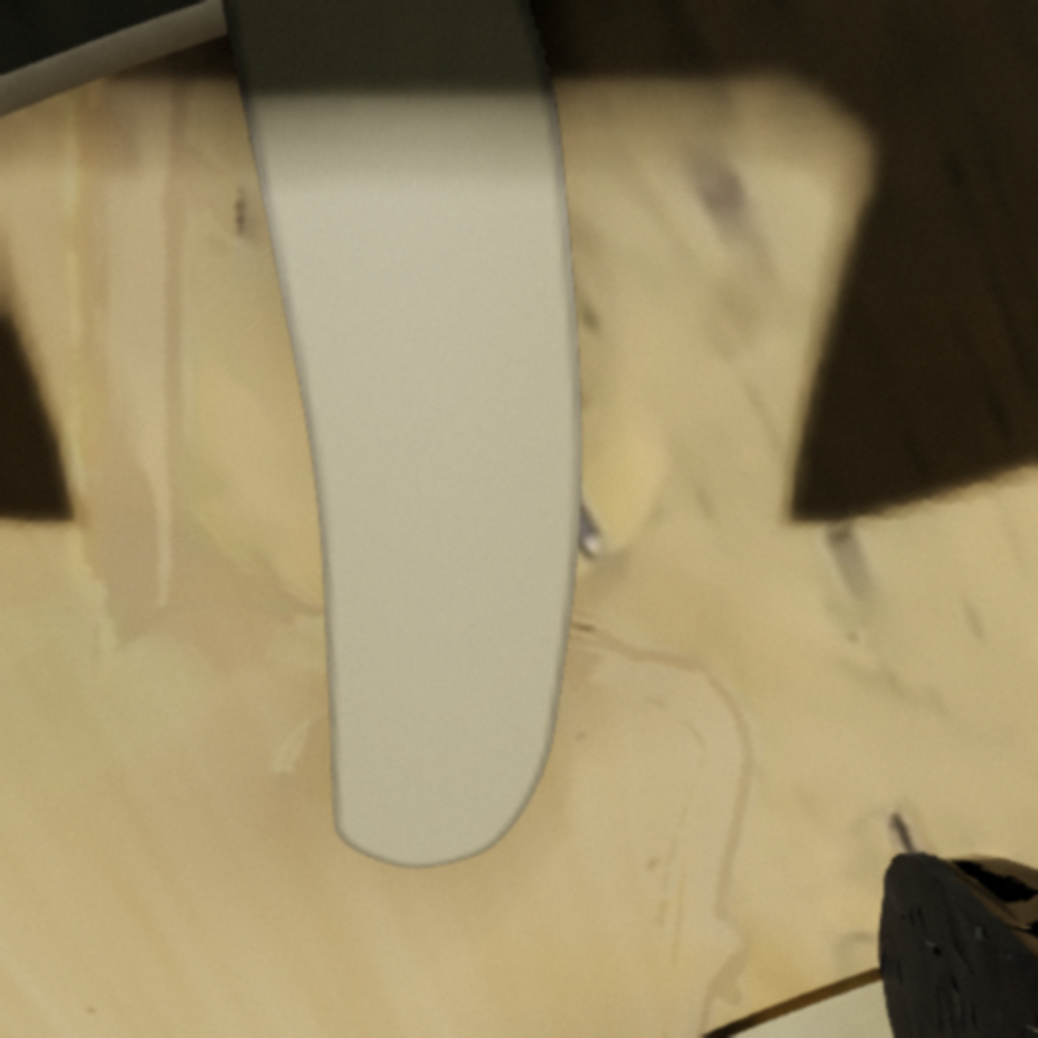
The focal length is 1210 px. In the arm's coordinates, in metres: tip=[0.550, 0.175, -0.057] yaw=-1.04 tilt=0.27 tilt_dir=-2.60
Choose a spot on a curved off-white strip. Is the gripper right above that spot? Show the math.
Curved off-white strip: at (465, 599)
Where the gripper would land: (436, 564)
Gap right in the picture ≈ 0.002 m
Gap up in the picture ≈ -0.004 m
Picture right, in the arm's axes = (cos(yaw), sin(yaw)) = (cos(-1.04), sin(-1.04)) = (0.506, -0.862)
Picture up, in the arm's axes = (-sin(yaw), cos(yaw)) = (0.862, 0.506)
Move = gap right * picture right + gap up * picture up = 0.002 * (0.506, -0.862) + (-0.004) * (0.862, 0.506) = (-0.002, -0.004) m
New position = tip + move = (0.550, 0.175) + (-0.002, -0.004) = (0.548, 0.171) m
Length of the move = sqrt((-0.002)^2 + (-0.004)^2) = 0.004 m
Lined up (within 0.02 m)? 0.004 < 0.02, so yes
